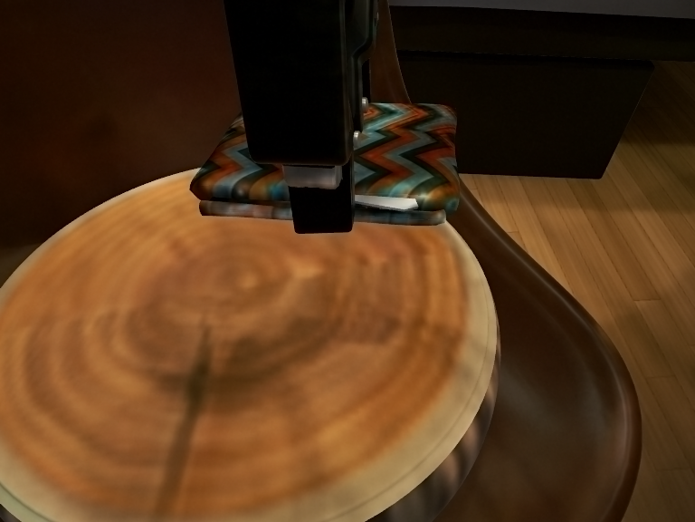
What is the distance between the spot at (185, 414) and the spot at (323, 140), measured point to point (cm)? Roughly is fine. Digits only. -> 20
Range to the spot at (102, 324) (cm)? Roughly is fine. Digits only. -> 33
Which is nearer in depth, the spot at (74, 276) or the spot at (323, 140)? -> spot at (323, 140)
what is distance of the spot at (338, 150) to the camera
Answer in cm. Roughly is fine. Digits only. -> 14
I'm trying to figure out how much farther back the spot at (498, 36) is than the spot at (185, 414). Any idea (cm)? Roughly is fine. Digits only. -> 73
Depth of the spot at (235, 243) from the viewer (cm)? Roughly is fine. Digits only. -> 39
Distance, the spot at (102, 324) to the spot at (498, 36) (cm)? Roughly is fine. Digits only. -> 94
